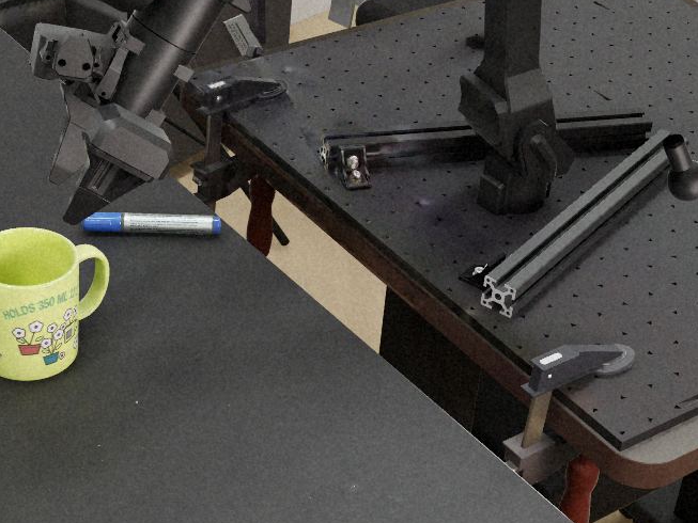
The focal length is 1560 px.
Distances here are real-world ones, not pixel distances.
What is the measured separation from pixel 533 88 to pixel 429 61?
0.328 m

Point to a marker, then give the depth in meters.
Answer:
(129, 220), 1.446 meters

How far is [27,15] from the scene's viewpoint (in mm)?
2555

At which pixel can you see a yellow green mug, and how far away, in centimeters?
(34, 295), 122.0 centimeters

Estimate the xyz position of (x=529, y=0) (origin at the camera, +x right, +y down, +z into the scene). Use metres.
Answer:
(0.152, -0.221, 1.326)

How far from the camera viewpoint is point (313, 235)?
9.207 feet

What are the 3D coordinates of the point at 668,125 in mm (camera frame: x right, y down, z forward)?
(327, -140, 1615)

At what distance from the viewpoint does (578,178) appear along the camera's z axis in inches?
59.65

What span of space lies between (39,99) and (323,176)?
0.360 metres

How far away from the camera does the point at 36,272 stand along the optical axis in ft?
4.274

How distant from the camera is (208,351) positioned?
4.338 ft

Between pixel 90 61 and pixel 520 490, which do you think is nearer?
pixel 90 61

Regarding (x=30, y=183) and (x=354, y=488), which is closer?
(x=354, y=488)

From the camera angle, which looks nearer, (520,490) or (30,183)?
(520,490)

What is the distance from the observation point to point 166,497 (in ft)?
3.851

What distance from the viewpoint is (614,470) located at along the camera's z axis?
1.220 m

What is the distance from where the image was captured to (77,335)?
50.78 inches

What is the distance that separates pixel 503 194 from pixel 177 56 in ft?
1.284

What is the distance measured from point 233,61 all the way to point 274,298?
1.238 feet
